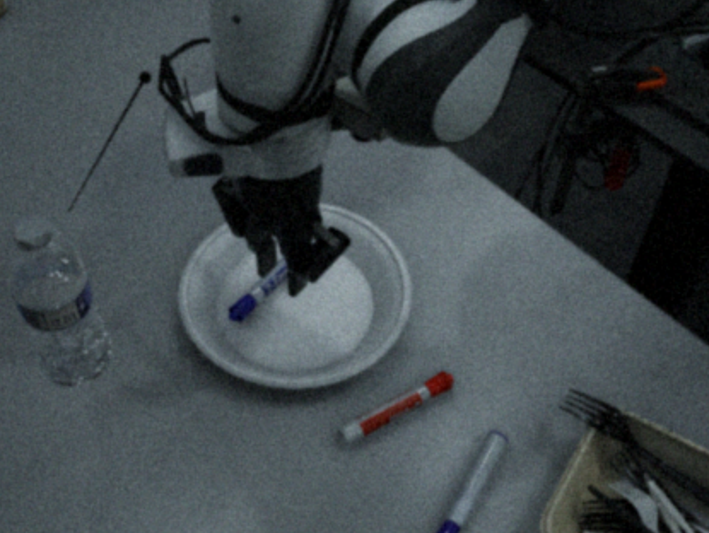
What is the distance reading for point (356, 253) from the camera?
3.399 feet

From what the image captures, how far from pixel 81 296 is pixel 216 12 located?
29.0 cm

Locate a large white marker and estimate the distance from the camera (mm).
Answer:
(494,438), 903 mm

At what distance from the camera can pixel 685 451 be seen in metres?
0.877

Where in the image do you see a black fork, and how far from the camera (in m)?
[619, 429], 0.875 m

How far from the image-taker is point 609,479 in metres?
0.898

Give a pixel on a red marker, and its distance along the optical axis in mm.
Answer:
(410, 398), 926 mm

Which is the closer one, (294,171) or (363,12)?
(363,12)

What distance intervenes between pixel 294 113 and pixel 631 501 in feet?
1.409

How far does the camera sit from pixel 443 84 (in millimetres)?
676

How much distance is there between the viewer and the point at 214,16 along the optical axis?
0.694 m

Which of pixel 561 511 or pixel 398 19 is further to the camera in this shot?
pixel 561 511

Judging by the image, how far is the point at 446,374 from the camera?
94.2 cm

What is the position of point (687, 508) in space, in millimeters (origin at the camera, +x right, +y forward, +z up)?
(287, 882, -209)

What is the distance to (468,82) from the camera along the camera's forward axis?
68.2 centimetres

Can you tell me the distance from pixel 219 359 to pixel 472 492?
25.6cm

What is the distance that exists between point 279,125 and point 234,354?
0.292 metres

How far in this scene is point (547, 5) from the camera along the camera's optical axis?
26.93 inches

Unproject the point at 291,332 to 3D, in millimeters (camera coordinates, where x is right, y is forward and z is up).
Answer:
(-61, 984, -64)

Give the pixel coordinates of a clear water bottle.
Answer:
(74, 345)

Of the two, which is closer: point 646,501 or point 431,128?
point 431,128
